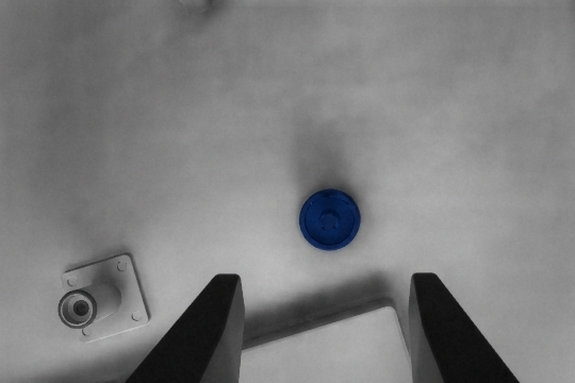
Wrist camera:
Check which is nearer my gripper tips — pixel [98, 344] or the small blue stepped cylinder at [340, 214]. It's the small blue stepped cylinder at [340, 214] that's closer.
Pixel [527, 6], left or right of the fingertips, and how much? 0.048 meters right.
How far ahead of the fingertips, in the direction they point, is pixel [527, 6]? About 0.070 meters.
